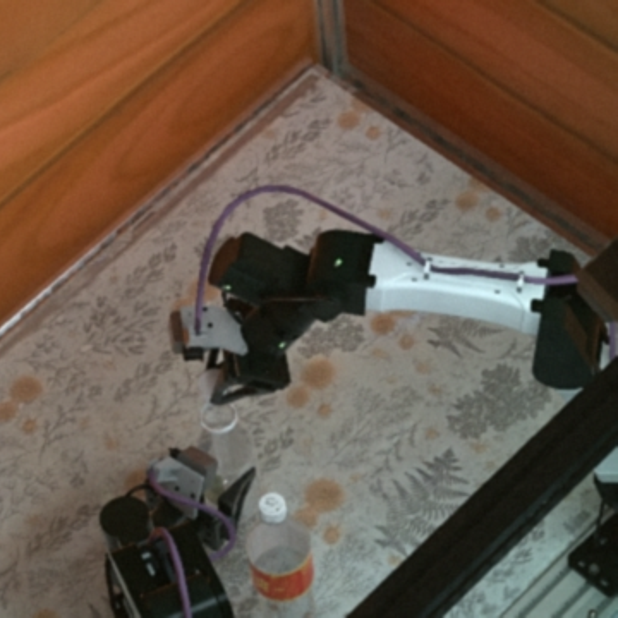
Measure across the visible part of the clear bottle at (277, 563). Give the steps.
Actual size ≈ 6.9 cm
Endpoints: (249, 567), (312, 559)
Size in the image = √((312 - 249)² + (567 - 559)²) = 64 px
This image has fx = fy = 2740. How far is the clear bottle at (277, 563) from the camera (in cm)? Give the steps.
Depth = focal length × actual size / size in the image = 2740 × 6.9 / 64 = 295.4 cm
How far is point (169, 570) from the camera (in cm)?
284.1
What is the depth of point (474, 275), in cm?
281.2
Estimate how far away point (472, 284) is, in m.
2.810
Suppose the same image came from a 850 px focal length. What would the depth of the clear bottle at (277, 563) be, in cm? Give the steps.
Depth = focal length × actual size / size in the image = 850 × 6.9 / 64 = 91.6 cm
